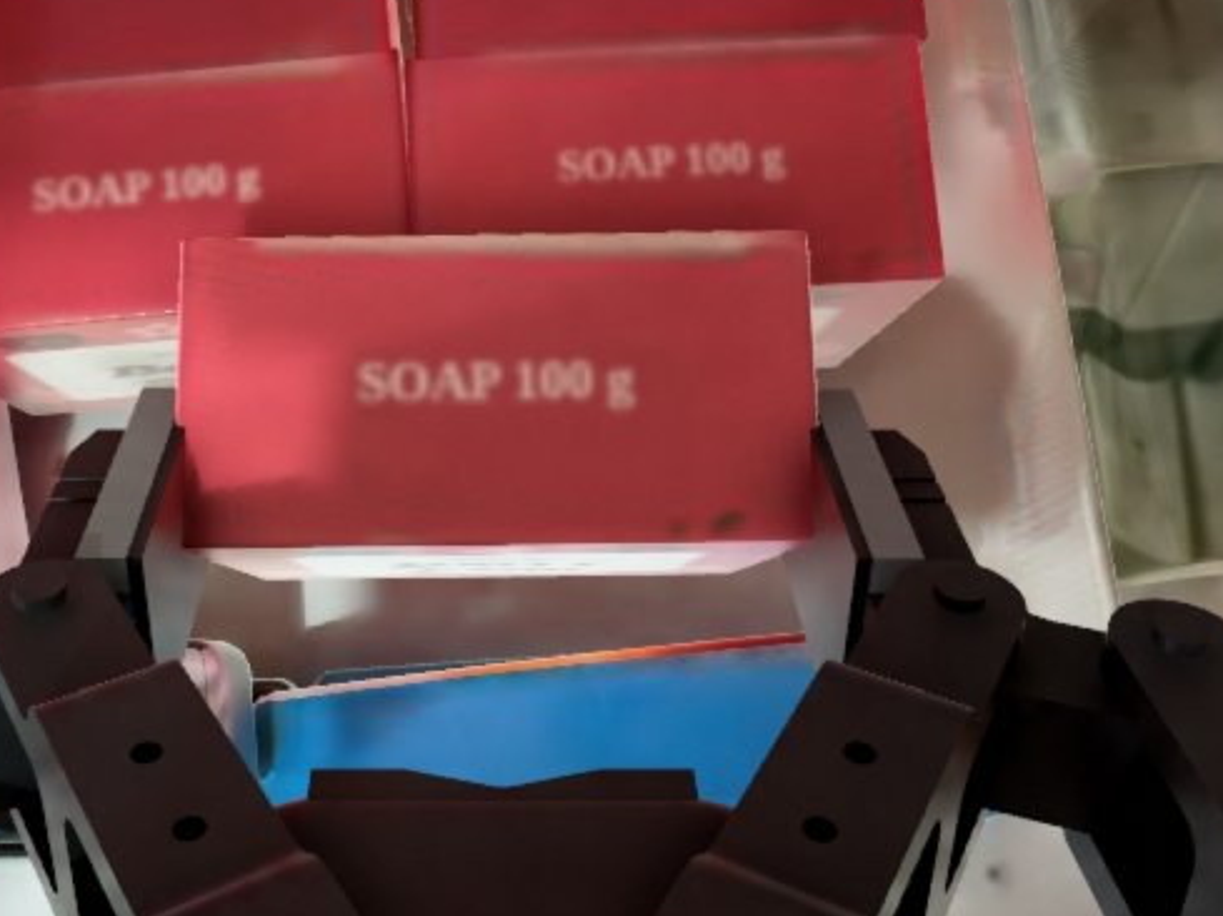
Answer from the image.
Camera distance of the red carton @ <468, 399>? 17.2 cm
3 cm: is the red carton @ <468, 399> wider than that? yes
